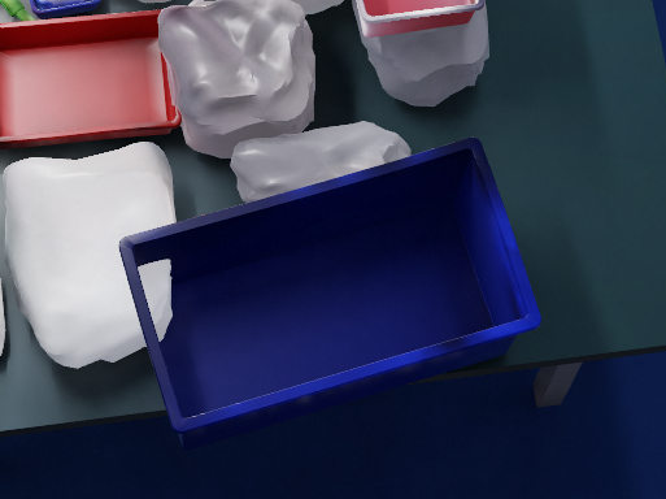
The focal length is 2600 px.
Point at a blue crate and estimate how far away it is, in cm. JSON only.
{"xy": [340, 291], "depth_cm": 345.2}
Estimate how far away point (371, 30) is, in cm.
341.4
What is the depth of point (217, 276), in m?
3.445
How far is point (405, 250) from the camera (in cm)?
348.4
